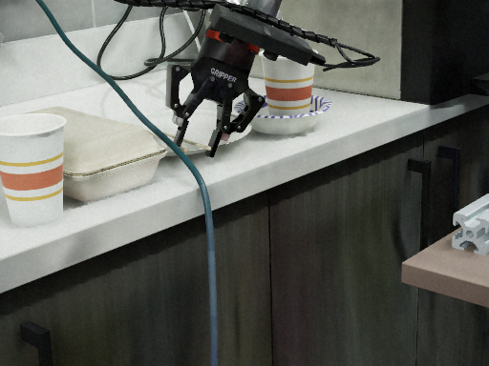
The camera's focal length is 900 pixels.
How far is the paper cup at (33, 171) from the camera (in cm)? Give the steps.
Physical span ~ 13.4 cm
Edges: (33, 113), (33, 225)
Span in pixels = 225 - 113 = 112 px
Distance = focal length * physical span / span in pixels = 900 * 13.4 / 112 = 107.7 cm
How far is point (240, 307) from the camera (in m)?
1.27
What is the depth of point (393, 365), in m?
1.63
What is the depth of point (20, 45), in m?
1.59
